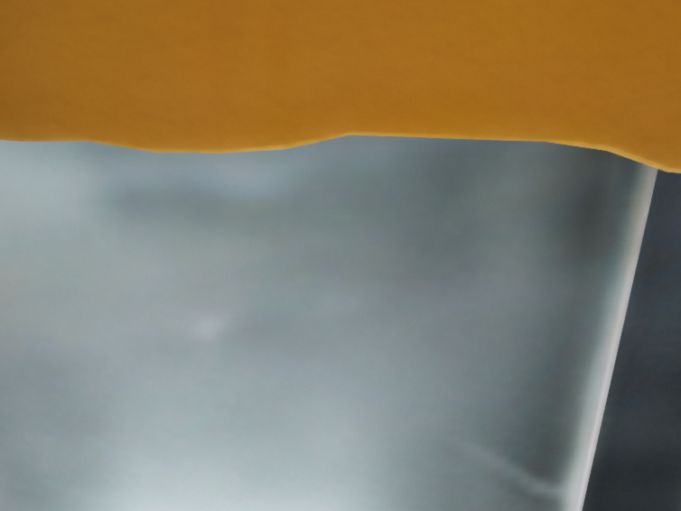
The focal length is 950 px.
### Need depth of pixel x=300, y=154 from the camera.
Roughly 13.3 cm.

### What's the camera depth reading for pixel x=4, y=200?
13.9 cm from the camera.

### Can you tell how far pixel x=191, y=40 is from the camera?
That's 6.6 cm.

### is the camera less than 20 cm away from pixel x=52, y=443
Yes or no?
yes

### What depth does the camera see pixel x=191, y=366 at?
15.8 cm from the camera.

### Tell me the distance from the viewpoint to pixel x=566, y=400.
About 16.2 cm from the camera.

